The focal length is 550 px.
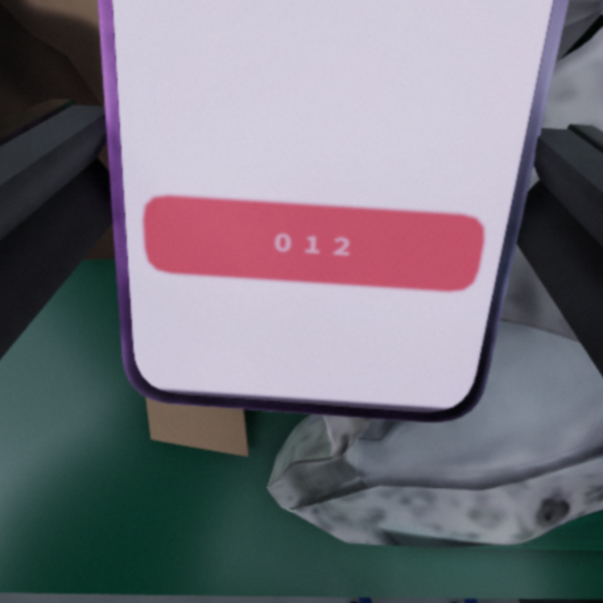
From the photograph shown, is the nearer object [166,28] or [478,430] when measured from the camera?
[166,28]

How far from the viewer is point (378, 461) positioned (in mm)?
269

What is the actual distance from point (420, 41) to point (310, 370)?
0.06m

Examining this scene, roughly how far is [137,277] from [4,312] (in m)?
0.04

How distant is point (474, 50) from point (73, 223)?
7.1 cm

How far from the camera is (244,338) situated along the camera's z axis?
0.11 m

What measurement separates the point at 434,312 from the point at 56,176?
0.230 feet

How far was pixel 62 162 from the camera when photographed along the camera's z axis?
80 millimetres

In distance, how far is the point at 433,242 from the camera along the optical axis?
0.10 metres

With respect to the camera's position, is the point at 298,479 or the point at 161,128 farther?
the point at 298,479

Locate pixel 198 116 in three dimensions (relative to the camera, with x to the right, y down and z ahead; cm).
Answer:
(-1.8, -3.2, 9.2)

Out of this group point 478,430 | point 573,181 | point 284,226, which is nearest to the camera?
point 573,181

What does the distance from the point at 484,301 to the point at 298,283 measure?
0.117 ft

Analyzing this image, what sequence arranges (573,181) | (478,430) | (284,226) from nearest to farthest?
(573,181) < (284,226) < (478,430)

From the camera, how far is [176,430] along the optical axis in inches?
10.17

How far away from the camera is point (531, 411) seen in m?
0.25

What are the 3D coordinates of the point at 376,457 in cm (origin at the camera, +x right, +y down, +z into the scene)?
(3.6, 7.4, 26.8)

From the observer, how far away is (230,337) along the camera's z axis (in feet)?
0.36

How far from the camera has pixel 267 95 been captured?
9.0cm

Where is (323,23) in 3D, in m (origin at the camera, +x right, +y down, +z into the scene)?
(0.004, -0.045, 0.085)

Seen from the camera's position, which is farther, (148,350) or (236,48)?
(148,350)

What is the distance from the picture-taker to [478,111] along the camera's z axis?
0.296 ft
